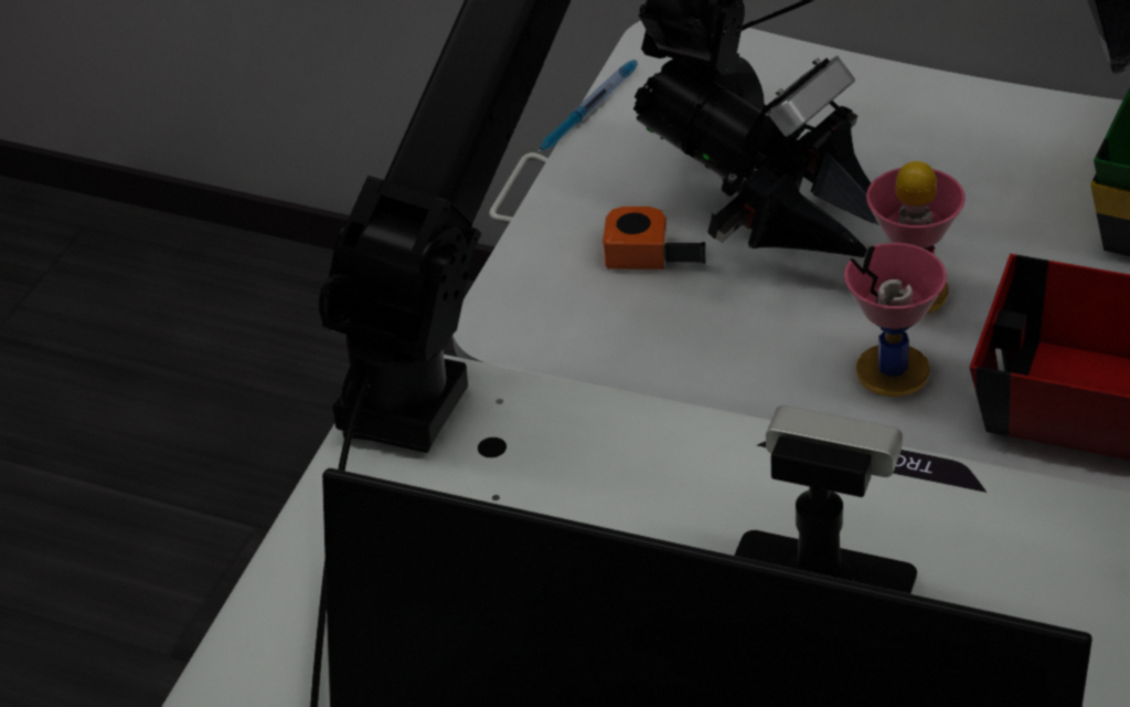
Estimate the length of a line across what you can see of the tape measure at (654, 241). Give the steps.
Physical span: about 4.9 cm
Edges: (654, 207), (654, 269)
Span in the image = 269 - 207 = 62 px
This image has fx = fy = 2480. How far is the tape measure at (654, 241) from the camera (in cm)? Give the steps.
Distance = focal length * physical span / span in the image = 2480 * 4.9 / 62 = 196.0 cm
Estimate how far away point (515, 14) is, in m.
1.580
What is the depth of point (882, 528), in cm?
153.1
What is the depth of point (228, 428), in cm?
274.0
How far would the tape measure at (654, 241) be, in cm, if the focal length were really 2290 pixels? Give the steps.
Distance = focal length * physical span / span in the image = 2290 * 4.9 / 62 = 181.0 cm
